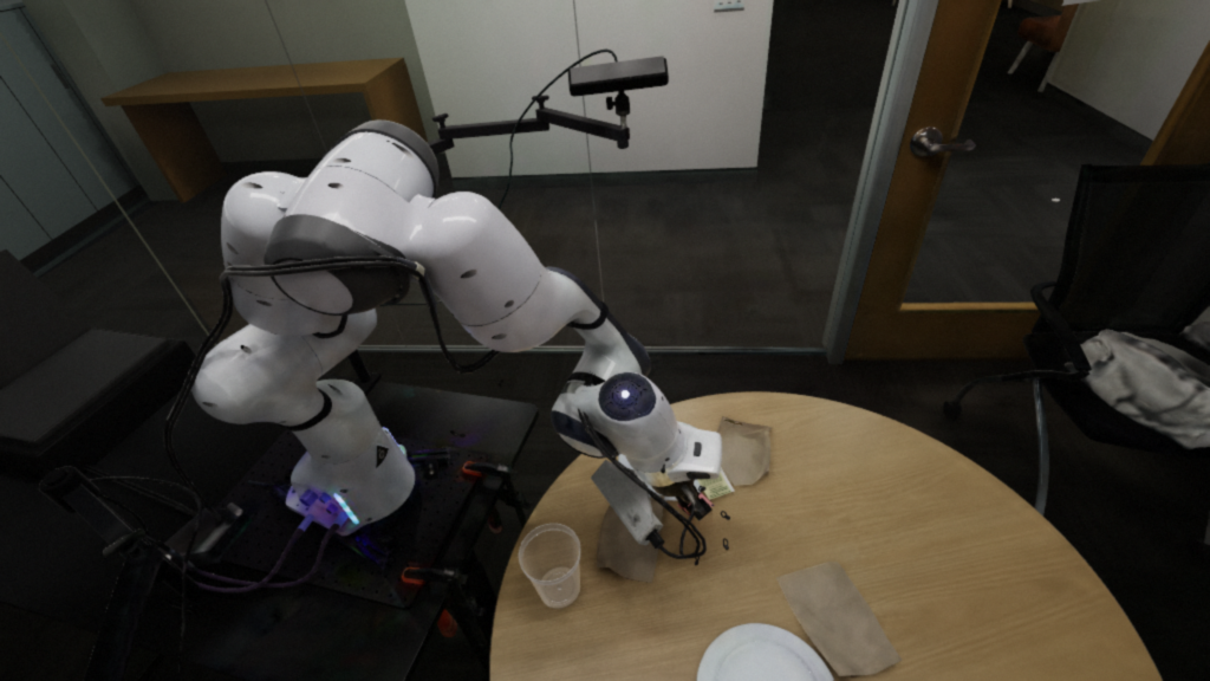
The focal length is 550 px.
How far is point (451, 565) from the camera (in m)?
0.907
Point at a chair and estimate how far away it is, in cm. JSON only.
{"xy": [1121, 212], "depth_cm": 145.6}
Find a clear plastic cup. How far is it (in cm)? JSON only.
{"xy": [546, 551], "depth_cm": 87.3}
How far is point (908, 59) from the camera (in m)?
1.532
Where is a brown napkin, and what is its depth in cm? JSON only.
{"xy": [831, 616], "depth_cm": 81.0}
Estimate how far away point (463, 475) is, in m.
1.034
